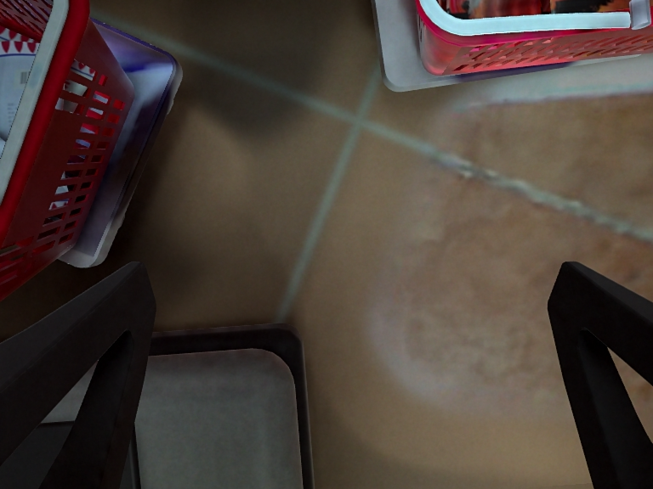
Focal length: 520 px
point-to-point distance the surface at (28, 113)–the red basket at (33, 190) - 7.2 cm
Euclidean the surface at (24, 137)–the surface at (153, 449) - 29.0 cm
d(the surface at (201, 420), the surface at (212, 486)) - 6.0 cm
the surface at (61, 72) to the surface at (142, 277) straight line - 24.1 cm
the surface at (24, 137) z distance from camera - 29.7 cm
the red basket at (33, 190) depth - 34.9 cm
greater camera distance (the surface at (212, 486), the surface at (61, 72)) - the surface at (212, 486)
